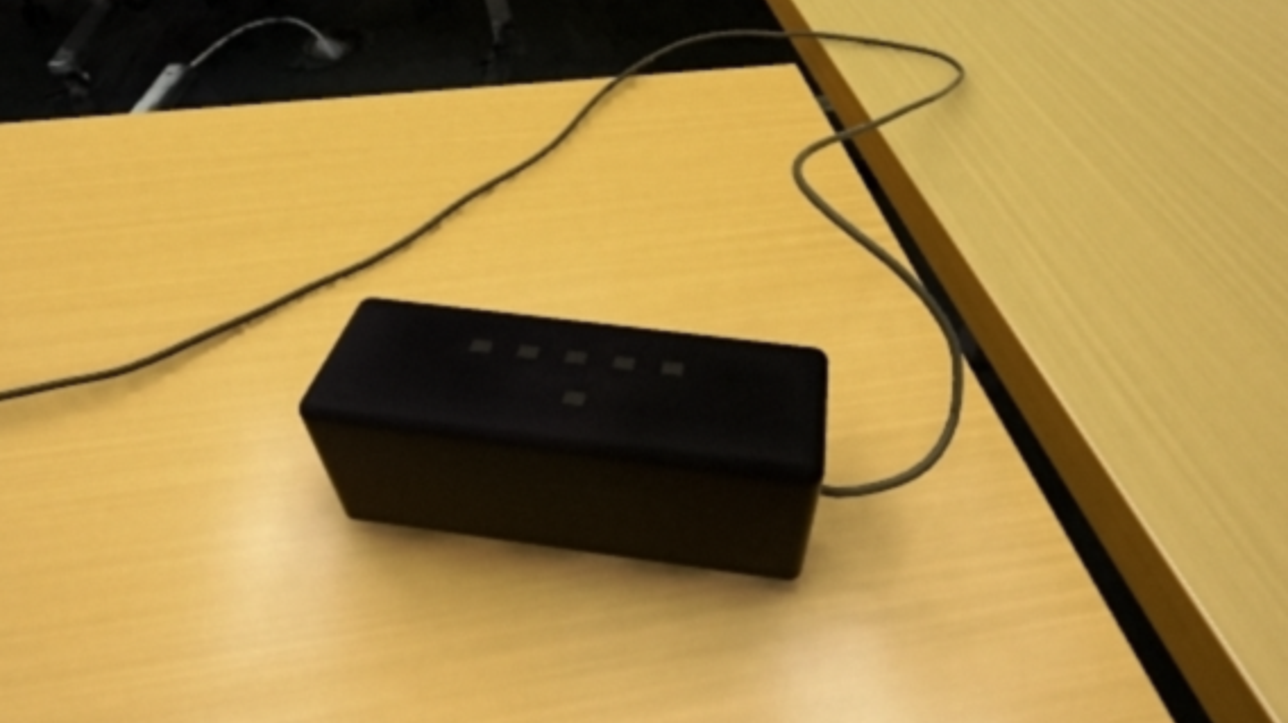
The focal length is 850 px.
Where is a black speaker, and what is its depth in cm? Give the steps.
Position in the image: (742, 424)
Edge pixels: (299, 401), (825, 467)
Span in pixels = √((825 - 299)² + (467 - 401)²) = 530 px
Actual span ≈ 18.3 cm
Depth = focal length · actual span / span in pixels = 850 · 18.3 / 530 = 29.3 cm
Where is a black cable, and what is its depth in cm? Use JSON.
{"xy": [887, 486], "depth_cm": 30.7}
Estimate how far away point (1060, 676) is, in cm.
30.7
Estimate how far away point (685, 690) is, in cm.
30.1
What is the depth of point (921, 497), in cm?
36.0
